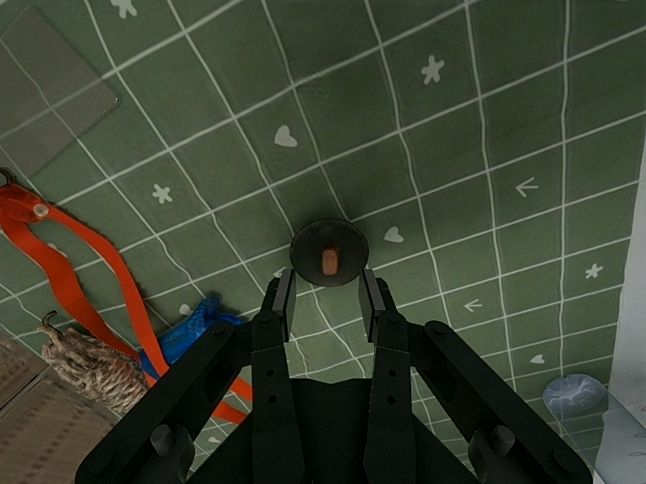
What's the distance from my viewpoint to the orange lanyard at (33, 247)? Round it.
20 cm
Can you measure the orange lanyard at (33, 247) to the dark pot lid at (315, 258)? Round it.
22 cm
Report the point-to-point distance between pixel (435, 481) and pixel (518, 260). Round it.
20 cm
